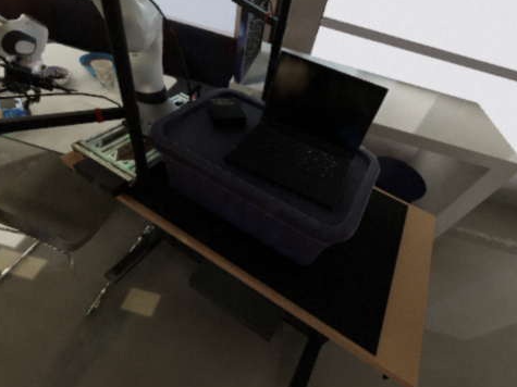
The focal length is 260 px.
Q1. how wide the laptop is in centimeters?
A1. 30.2cm

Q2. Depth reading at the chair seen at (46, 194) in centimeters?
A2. 121.4cm

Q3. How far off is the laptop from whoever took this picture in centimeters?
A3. 78.0cm

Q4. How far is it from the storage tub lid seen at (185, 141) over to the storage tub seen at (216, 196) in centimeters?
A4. 17.1cm

